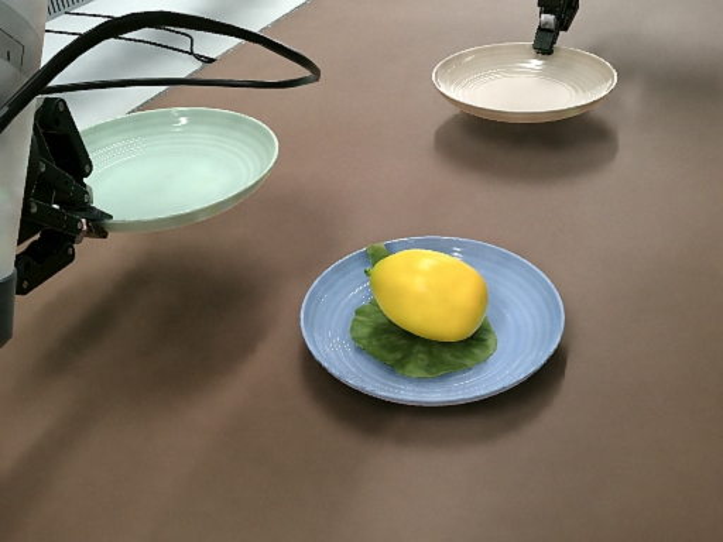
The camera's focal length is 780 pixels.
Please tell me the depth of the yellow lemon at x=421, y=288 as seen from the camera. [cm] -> approximately 55.2 cm
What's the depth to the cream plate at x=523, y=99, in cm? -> approximately 85.9 cm
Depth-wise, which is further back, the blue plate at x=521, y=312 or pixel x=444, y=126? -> pixel x=444, y=126
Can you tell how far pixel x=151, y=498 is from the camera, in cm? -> approximately 49.3 cm
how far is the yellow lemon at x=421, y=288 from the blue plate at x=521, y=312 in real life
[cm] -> approximately 10.4 cm
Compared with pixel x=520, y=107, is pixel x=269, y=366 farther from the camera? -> no
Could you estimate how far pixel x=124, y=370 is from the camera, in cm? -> approximately 59.5 cm
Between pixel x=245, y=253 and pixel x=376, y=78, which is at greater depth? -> pixel x=376, y=78
